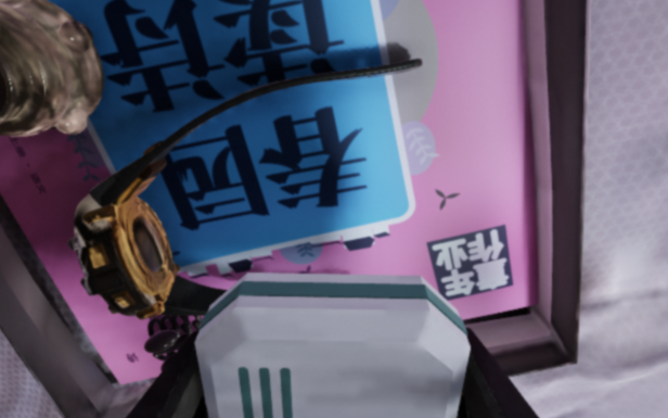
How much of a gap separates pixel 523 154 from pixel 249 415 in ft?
0.450

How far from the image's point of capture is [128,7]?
14.5 centimetres

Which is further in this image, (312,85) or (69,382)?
(69,382)

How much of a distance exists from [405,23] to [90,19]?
0.351 feet

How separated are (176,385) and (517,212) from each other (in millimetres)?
148

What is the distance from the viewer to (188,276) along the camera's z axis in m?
0.195

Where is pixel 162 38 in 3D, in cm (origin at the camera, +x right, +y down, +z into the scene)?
(-6.0, -5.9, 14.9)

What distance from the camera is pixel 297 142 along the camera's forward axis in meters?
0.167

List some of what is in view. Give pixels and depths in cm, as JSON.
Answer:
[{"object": "shallow rectangular tray", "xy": [524, 339], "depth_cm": 19.8}, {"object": "gold black wristwatch", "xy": [120, 236], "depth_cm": 14.6}]

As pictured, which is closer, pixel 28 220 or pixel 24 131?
pixel 24 131

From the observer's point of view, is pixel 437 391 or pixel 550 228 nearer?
pixel 437 391

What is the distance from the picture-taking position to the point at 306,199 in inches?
7.01

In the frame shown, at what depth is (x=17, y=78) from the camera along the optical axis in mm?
125

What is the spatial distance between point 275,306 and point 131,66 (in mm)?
112

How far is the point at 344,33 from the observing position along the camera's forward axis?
0.490 feet

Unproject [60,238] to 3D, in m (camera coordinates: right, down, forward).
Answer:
(-0.117, 0.012, 0.185)

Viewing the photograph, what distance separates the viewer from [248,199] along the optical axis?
178mm

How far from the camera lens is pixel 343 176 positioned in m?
0.173
